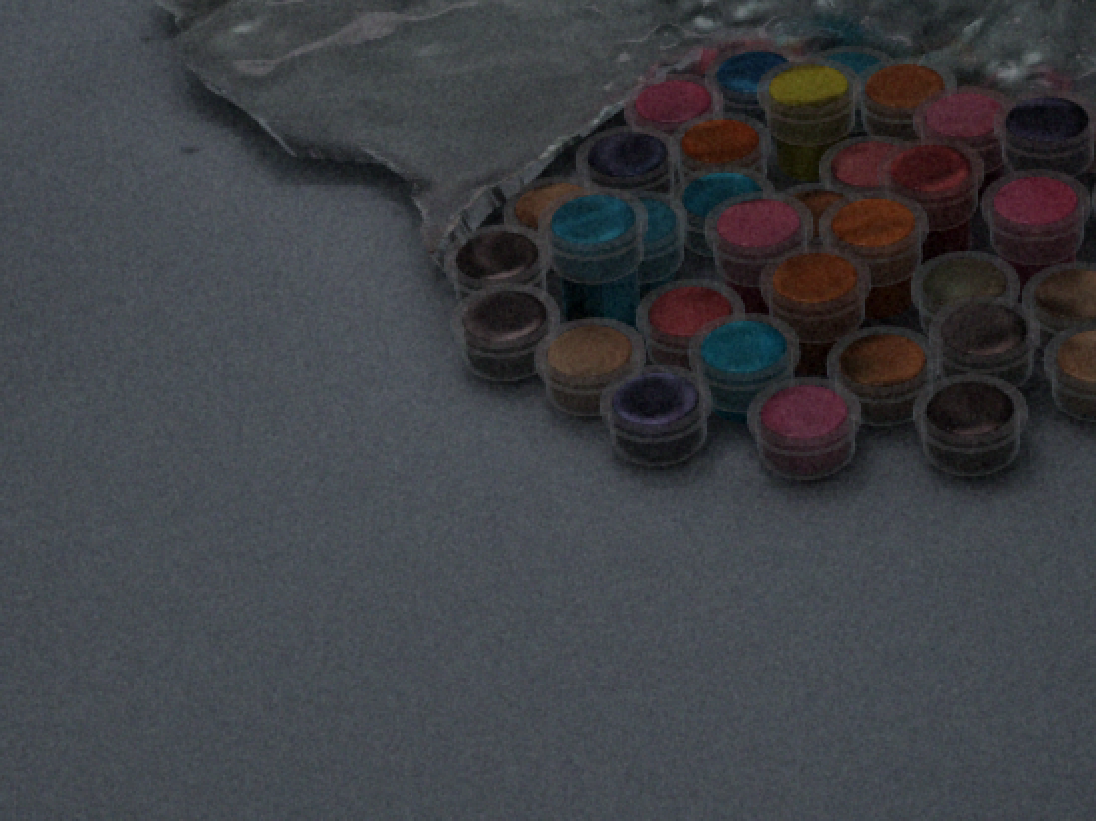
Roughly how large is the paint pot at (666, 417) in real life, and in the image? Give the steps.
Real span ~ 2.4 cm
Edge pixels: (601, 415), (708, 415)
Span in pixels = 708 - 601 = 107 px
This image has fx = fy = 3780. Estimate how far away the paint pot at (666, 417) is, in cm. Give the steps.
Distance from the camera = focal length * real span / span in pixels = 3780 * 2.4 / 107 = 84.8 cm
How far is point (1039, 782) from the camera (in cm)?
75.4
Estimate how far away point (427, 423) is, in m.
0.864
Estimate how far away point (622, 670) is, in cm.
79.0
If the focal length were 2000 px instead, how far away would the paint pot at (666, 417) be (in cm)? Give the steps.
Distance from the camera = focal length * real span / span in pixels = 2000 * 2.4 / 107 = 44.9 cm
